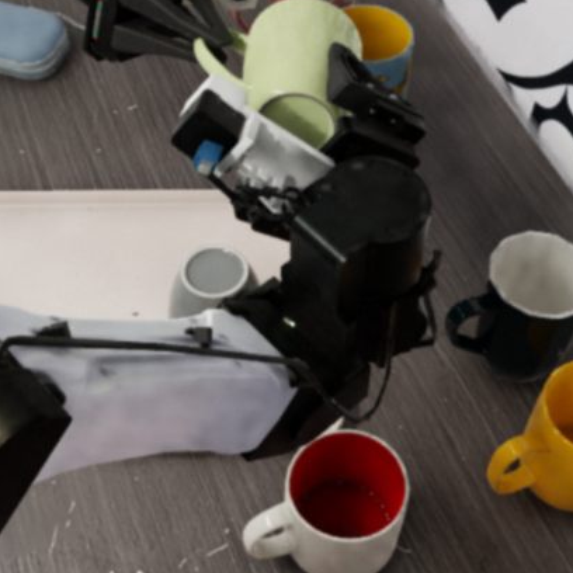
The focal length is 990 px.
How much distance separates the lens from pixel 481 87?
41.37 inches

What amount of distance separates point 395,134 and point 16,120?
0.52 meters

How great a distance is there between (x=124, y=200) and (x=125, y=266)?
0.244 feet

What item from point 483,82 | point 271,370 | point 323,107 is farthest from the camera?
point 483,82

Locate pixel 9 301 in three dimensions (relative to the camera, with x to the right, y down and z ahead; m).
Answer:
(-0.236, 0.012, 0.861)

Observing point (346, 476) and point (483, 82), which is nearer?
point (346, 476)

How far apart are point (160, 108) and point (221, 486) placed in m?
0.43

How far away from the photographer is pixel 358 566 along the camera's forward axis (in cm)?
68.9

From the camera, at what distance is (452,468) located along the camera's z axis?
779mm

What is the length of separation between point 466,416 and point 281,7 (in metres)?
0.36

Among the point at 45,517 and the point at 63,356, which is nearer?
the point at 63,356

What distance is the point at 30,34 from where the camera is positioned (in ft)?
3.34

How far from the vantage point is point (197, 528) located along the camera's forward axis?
0.75m

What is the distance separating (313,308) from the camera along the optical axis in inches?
21.31

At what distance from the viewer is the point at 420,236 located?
503 millimetres

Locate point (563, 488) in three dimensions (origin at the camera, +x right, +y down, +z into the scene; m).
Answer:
(0.203, 0.147, 0.720)

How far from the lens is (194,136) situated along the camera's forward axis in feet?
1.86
